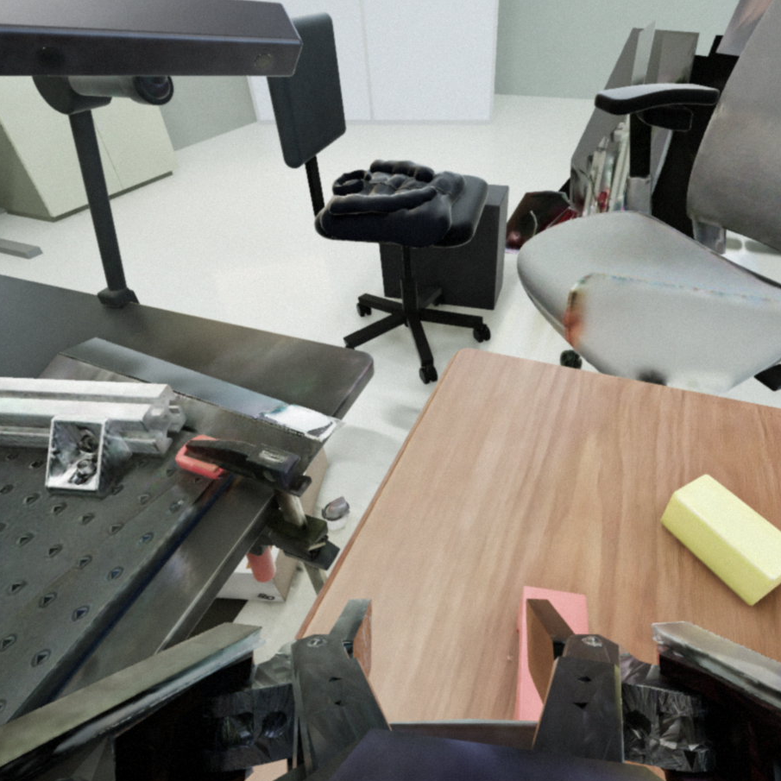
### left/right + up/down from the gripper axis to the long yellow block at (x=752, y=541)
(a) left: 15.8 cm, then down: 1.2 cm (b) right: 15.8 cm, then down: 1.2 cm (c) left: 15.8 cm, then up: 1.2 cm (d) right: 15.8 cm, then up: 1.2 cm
d

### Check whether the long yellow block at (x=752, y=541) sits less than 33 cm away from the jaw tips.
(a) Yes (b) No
a

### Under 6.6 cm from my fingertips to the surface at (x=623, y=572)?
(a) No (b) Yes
a

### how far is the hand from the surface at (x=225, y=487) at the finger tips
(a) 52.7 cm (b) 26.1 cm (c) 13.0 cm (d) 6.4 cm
b

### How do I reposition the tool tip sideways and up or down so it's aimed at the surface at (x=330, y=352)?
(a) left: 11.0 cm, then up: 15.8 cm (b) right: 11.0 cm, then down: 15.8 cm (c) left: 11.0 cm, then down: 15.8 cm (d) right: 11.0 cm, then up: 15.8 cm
a

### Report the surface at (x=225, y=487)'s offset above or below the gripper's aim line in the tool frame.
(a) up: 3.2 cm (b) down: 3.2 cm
a

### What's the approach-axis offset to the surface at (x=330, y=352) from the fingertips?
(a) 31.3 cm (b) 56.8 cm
a

